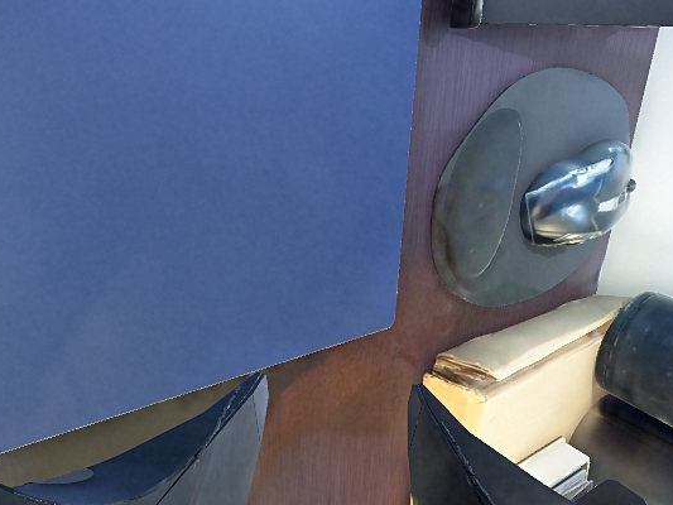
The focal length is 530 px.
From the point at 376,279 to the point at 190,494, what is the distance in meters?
0.22

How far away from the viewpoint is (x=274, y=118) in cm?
22.9

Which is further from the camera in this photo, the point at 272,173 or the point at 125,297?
the point at 272,173

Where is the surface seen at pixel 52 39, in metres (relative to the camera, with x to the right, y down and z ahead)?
(-0.092, -0.069, 0.174)

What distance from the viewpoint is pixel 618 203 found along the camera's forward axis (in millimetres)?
391

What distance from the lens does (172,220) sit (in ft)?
0.71

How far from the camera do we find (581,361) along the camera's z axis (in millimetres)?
420

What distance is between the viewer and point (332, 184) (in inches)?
10.17

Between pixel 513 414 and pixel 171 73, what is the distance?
0.32 metres

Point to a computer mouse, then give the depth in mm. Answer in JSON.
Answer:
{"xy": [600, 186], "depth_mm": 376}

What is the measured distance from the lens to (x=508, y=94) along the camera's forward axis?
34.0 centimetres

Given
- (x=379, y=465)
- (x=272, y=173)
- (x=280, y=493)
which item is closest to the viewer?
(x=272, y=173)

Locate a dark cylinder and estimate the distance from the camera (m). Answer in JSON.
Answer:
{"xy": [649, 349], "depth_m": 0.403}

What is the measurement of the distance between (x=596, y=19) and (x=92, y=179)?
28.2 cm

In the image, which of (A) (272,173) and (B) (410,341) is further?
(B) (410,341)

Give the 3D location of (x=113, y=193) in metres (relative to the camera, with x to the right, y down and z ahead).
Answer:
(-0.083, -0.022, 0.200)

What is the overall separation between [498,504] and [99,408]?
195 mm

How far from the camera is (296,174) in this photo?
24.4 cm

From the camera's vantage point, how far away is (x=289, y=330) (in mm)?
271
